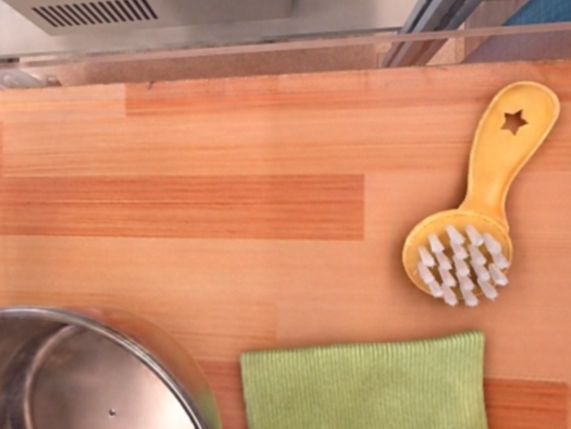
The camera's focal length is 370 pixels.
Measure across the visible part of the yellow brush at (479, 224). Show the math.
Real size ≈ 9.7 cm
Endpoints: (435, 297), (557, 98)
Size in pixels = √((557 − 435)² + (297 − 98)²) = 233 px
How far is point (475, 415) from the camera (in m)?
0.157
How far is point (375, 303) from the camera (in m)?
0.169
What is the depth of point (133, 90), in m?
0.185
